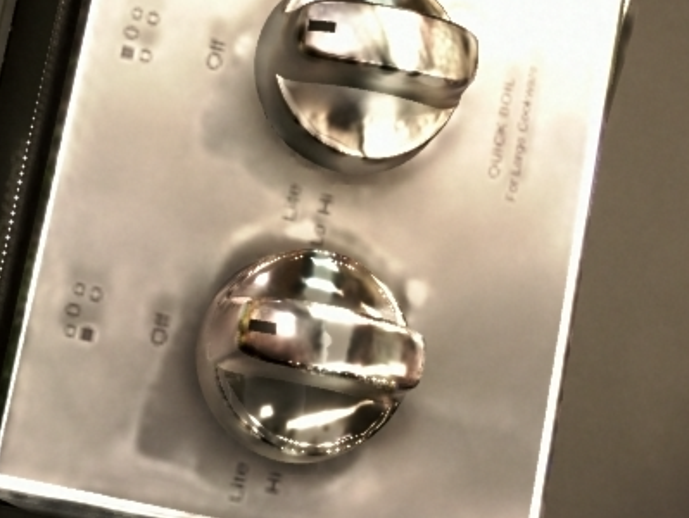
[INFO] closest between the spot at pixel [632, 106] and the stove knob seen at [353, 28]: The stove knob seen at [353, 28]
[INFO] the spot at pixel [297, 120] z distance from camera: 466 millimeters
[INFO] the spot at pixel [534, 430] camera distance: 489 millimeters
